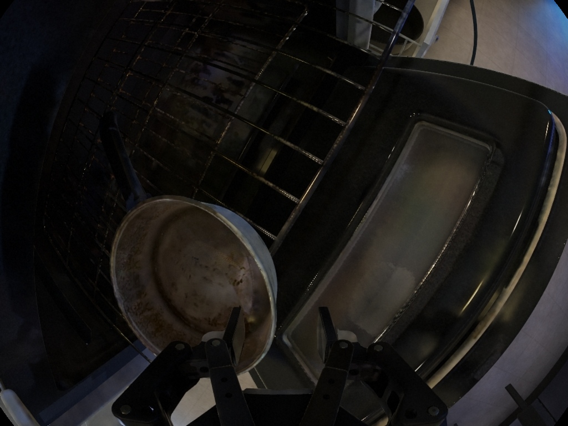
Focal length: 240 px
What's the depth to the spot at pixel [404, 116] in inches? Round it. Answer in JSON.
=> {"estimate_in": 11}
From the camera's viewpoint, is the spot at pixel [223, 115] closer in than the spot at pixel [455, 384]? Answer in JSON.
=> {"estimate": false}
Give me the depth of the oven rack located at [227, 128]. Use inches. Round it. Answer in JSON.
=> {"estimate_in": 12}
